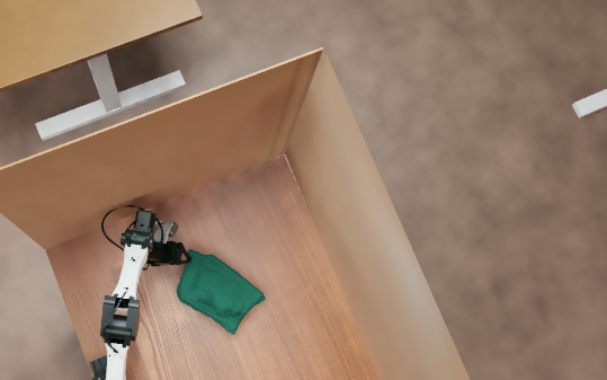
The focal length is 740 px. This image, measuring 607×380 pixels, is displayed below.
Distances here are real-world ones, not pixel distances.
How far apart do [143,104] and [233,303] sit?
50.39 inches

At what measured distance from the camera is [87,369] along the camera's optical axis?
2.892 metres

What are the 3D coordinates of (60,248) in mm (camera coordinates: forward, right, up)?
(2271, -755, -182)

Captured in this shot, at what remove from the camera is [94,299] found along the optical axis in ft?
7.373

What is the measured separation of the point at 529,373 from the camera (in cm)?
312.8

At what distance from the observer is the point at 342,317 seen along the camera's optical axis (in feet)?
7.668

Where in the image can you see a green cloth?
[201, 291]

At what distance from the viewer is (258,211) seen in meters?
2.385

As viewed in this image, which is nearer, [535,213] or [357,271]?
[357,271]

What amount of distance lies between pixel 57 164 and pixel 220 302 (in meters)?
0.788

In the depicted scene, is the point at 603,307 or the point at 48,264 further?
the point at 603,307

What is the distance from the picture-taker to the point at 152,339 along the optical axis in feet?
7.353

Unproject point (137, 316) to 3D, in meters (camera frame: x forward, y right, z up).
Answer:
(1.902, -0.429, -0.327)

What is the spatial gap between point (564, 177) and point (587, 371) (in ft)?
2.765

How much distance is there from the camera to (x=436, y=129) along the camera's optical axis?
334.6 cm

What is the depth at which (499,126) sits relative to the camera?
339.0cm

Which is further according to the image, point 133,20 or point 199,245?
point 133,20

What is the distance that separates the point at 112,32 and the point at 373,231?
121.6cm
